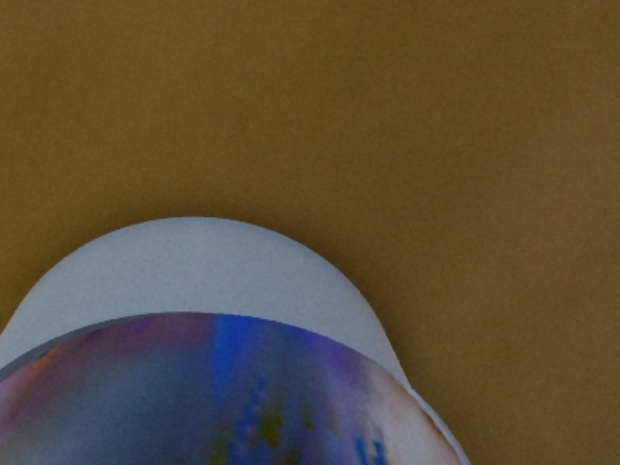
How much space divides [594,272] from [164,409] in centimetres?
10.9

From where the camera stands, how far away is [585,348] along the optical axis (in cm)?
16.7

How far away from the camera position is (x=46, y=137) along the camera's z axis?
14.1 centimetres

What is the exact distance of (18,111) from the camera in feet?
0.455

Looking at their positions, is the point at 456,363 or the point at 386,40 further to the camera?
the point at 456,363

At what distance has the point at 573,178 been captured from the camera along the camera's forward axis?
0.508 feet

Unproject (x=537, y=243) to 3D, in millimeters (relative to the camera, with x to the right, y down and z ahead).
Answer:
(44, 2, 158)

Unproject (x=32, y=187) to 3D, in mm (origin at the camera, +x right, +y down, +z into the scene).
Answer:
(-53, -9, 143)

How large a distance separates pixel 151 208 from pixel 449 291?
61 millimetres

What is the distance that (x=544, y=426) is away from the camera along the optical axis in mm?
172

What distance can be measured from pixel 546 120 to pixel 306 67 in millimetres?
46

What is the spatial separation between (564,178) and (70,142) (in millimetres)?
94

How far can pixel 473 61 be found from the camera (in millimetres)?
146

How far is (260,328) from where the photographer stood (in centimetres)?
10.0

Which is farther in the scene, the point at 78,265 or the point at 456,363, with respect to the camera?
the point at 456,363

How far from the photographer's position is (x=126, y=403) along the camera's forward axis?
8.1 centimetres

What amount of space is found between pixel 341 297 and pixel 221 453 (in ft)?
0.218

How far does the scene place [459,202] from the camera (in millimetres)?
154

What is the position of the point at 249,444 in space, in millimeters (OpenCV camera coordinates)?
(-6, 20, 75)
